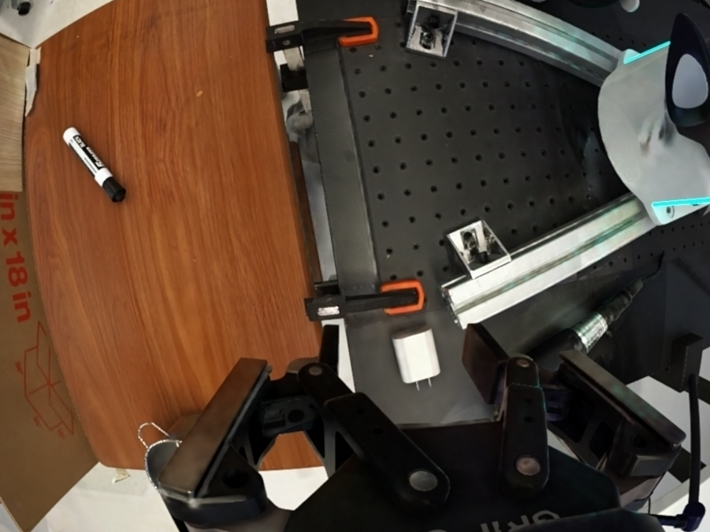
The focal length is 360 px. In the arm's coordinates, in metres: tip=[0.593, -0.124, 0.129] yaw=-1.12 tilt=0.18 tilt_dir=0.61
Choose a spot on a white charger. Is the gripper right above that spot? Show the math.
White charger: at (416, 358)
Where the gripper would land: (375, 282)
Error right in the picture ≈ 0.039 m
Error up in the picture ≈ -0.068 m
Picture right, in the arm's axes = (cos(yaw), sin(yaw)) = (cos(-1.12), sin(-1.12)) = (0.436, -0.900)
Picture up, in the arm's axes = (-sin(yaw), cos(yaw)) = (0.900, 0.436)
Move = error right · picture right + error up · picture up = 0.039 · (0.436, -0.900) + (-0.068) · (0.900, 0.436) = (-0.044, -0.065) m
Target = tip + move = (0.593, -0.124) + (-0.044, -0.065) = (0.549, -0.189) m
Length of the move = √((-0.044)² + (-0.065)²) = 0.078 m
Lined up (within 0.02 m)? 0.078 ≥ 0.02, so no
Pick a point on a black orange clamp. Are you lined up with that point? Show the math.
Black orange clamp: at (366, 33)
Where the gripper would land: (375, 282)
Error right in the picture ≈ -0.011 m
Error up in the picture ≈ 0.248 m
Picture right, in the arm's axes = (cos(yaw), sin(yaw)) = (cos(-1.12), sin(-1.12)) = (0.436, -0.900)
Picture up, in the arm's axes = (-sin(yaw), cos(yaw)) = (0.900, 0.436)
Move = error right · picture right + error up · picture up = -0.011 · (0.436, -0.900) + 0.248 · (0.900, 0.436) = (0.218, 0.118) m
Target = tip + move = (0.593, -0.124) + (0.218, 0.118) = (0.811, -0.006) m
Length of the move = √(0.218² + 0.118²) = 0.248 m
Lined up (within 0.02 m)? 0.248 ≥ 0.02, so no
